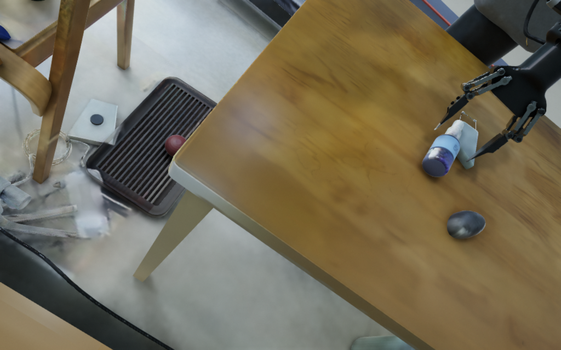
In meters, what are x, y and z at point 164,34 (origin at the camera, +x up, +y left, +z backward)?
(0.517, 0.428, -1.403)

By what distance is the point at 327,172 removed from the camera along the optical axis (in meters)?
0.49

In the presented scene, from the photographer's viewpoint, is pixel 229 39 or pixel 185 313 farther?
pixel 229 39

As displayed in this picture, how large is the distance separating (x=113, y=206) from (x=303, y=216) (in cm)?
81.4

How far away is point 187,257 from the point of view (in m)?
1.12

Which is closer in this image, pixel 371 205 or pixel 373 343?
pixel 371 205

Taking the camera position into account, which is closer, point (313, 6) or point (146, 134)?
point (313, 6)

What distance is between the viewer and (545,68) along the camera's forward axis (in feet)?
1.64

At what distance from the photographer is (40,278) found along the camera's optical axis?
0.95 m

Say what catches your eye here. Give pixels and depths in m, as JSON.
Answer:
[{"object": "small blue bottle", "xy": [443, 146], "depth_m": 0.560}, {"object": "flat white box", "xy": [103, 120], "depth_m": 1.149}, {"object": "wooden chair", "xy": [37, 35], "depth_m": 0.803}]

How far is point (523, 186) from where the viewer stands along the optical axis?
26.17 inches

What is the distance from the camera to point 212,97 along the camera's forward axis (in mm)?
1380

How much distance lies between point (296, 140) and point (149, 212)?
73.9 centimetres

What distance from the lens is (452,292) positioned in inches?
19.84

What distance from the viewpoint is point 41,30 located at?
2.654 ft

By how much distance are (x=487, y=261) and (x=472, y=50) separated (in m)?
0.49

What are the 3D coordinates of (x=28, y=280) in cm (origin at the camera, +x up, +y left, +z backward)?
(-26.0, 62.2, -94.1)

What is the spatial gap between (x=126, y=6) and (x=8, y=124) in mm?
467
